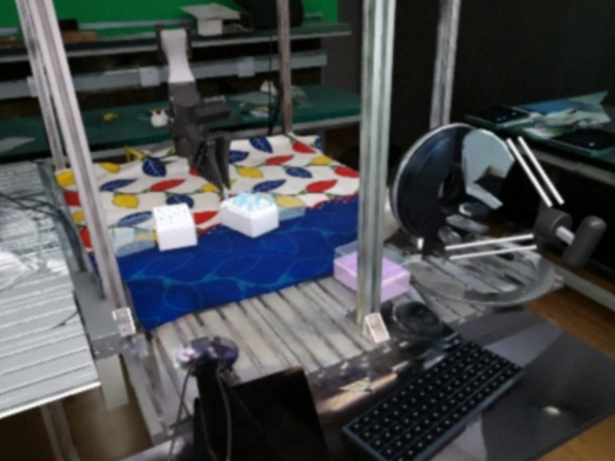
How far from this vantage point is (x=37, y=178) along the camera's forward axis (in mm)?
1413

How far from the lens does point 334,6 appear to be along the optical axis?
9.359 feet

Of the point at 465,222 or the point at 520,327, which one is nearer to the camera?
the point at 520,327

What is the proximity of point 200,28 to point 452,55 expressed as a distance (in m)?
1.476

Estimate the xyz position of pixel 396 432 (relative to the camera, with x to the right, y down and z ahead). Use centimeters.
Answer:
(11.4, 25.9, 68.5)

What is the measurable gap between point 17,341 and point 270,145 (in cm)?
120.4

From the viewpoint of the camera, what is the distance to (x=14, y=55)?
2.066 m

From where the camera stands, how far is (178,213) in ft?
3.989

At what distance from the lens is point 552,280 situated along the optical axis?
1021 millimetres

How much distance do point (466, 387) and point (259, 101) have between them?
2063 millimetres

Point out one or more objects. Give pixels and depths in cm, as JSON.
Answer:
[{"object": "handset", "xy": [498, 115], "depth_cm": 209.1}, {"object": "keyboard", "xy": [407, 427], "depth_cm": 69.5}]

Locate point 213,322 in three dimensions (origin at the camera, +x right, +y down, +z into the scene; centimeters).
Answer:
(-16.5, 16.0, 93.2)

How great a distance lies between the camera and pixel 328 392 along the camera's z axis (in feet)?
2.588

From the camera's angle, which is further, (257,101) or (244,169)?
(257,101)

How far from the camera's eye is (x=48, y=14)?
70.9cm

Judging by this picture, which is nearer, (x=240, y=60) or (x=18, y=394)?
(x=18, y=394)

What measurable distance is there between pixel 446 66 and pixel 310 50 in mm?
1792

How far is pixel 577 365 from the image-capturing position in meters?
0.836
